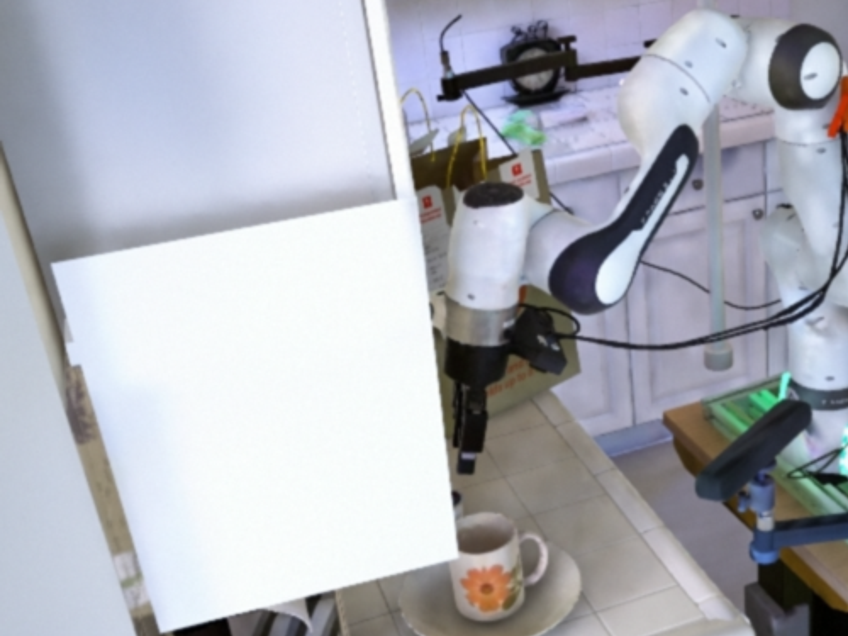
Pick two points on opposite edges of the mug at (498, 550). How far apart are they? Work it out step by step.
True size: about 12.1 cm
Edges: (498, 513), (498, 618)
Size in pixels = 618 - 513 = 105 px
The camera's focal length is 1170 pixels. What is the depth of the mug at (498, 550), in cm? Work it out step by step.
Depth = focal length * true size / size in pixels = 1170 * 12.1 / 105 = 134.8 cm
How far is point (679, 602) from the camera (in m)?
1.370
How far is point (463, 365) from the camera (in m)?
1.376
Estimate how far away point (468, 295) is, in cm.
134.2
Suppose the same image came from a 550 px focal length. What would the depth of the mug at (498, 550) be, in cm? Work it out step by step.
Depth = focal length * true size / size in pixels = 550 * 12.1 / 105 = 63.4 cm
